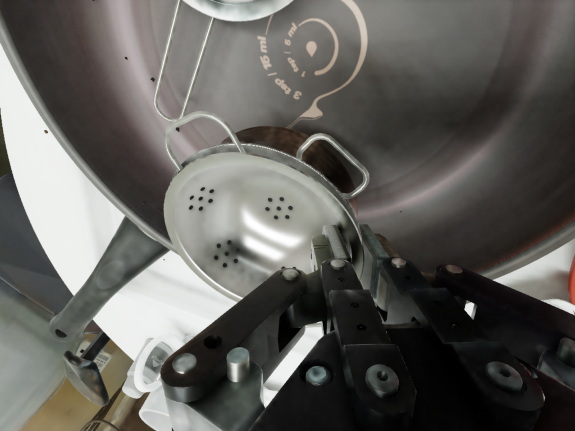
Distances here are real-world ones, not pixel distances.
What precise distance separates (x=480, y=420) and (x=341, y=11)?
0.592ft

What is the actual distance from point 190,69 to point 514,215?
0.212 metres

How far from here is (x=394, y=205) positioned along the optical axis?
0.228 meters

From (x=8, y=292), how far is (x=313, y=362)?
1.330m

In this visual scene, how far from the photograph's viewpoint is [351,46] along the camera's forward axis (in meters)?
0.177

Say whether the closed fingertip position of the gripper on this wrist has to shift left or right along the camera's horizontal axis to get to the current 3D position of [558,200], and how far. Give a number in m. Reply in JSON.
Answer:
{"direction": "right", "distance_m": 0.104}

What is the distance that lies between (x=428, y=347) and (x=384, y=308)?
40 millimetres

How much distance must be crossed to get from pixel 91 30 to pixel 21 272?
1.001 meters

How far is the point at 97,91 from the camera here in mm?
215

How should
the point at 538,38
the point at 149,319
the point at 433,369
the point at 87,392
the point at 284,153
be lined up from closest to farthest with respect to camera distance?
the point at 433,369 < the point at 284,153 < the point at 538,38 < the point at 149,319 < the point at 87,392

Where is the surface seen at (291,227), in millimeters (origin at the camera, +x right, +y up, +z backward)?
(2, -7, -187)

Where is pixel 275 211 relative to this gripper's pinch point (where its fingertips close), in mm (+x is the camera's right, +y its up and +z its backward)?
(-35, 16, -15)

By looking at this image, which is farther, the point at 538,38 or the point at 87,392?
the point at 87,392

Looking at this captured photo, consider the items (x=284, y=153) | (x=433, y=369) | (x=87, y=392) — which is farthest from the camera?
(x=87, y=392)

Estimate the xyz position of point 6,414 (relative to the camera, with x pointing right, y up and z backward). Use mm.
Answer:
(-798, -565, -924)

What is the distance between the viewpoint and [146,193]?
239 mm

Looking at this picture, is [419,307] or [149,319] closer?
[419,307]

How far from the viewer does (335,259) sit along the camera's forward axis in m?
0.127

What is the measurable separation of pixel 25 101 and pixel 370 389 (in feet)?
1.119

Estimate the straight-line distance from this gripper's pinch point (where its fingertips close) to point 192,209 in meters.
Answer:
0.081

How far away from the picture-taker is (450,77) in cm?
17.3

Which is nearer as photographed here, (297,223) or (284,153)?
(284,153)

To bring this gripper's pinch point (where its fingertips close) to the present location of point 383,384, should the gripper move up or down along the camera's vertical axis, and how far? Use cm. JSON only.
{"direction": "down", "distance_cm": 2.0}

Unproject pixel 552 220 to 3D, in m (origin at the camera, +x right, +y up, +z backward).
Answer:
(0.129, -0.003, -0.159)

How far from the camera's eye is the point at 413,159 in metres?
0.206

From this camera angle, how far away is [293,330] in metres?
0.120

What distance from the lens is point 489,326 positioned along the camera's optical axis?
10.7 cm
